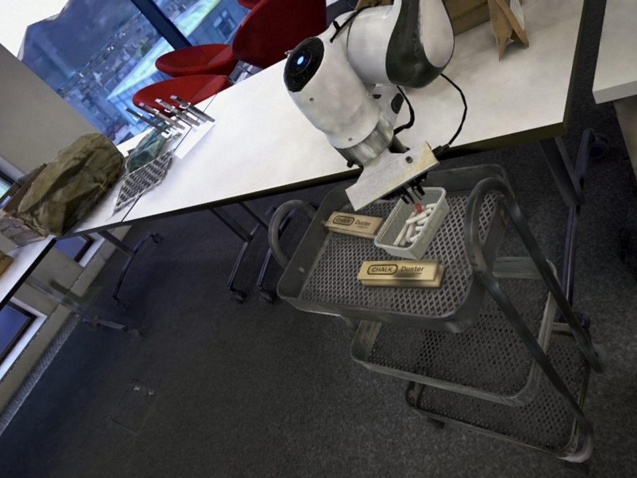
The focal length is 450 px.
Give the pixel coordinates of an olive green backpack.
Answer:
[47, 205]

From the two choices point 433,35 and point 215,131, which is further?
point 215,131

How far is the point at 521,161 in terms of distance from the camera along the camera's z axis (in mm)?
1695

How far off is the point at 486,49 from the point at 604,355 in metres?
0.71

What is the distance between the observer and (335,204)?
100.1 centimetres

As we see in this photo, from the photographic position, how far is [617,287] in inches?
47.60

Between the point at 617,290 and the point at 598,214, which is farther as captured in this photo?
the point at 598,214

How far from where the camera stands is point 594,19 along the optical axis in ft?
6.43

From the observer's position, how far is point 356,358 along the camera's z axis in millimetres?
1028

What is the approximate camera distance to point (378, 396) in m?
1.43

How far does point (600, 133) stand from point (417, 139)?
0.96 metres

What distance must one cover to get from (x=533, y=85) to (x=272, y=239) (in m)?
0.53

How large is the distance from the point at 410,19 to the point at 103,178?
5.913ft

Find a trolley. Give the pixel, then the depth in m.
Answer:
(448,320), 0.623 m

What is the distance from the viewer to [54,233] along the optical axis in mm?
2031

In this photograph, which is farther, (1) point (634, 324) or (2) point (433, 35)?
(1) point (634, 324)

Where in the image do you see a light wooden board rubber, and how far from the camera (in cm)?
(350, 220), 91.9 cm

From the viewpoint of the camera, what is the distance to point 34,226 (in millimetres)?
1998

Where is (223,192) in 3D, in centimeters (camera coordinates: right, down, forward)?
(-26.9, -13.0, 126.6)

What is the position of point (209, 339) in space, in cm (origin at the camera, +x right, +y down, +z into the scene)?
(-53.3, 48.9, 219.1)
